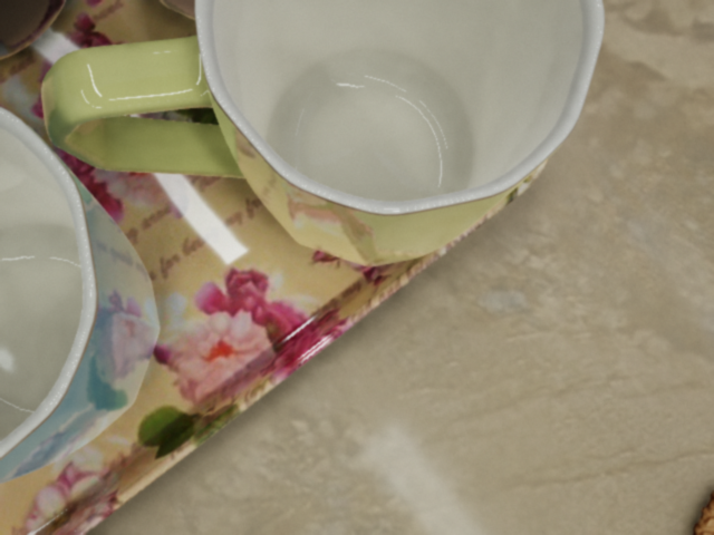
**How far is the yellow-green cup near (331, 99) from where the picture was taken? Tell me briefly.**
27.8 centimeters or so.

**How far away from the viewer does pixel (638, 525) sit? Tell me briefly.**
27.5 centimeters.

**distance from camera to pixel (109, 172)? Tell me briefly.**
I'd estimate 27.9 centimeters.

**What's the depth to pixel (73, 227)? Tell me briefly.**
That's 25.7 centimeters.

